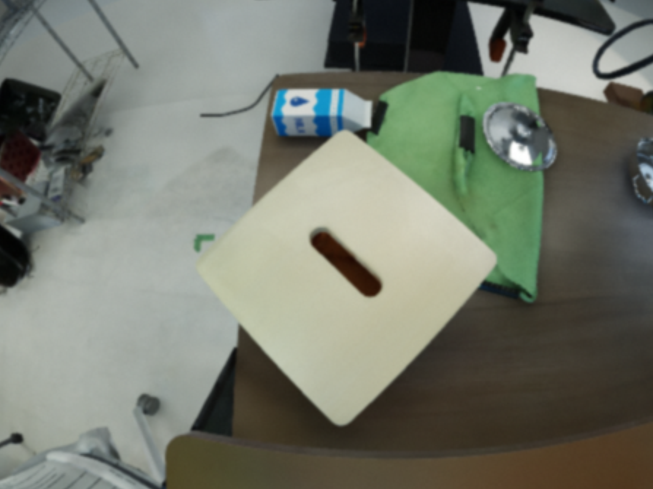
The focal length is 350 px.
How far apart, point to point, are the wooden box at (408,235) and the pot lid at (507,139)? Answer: 9.1 inches.
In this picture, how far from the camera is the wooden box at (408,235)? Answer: 8.8 inches.
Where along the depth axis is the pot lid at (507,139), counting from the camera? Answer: 13.9 inches.
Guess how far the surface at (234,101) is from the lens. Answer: 52.5 inches.
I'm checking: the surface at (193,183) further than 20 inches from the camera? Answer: Yes.
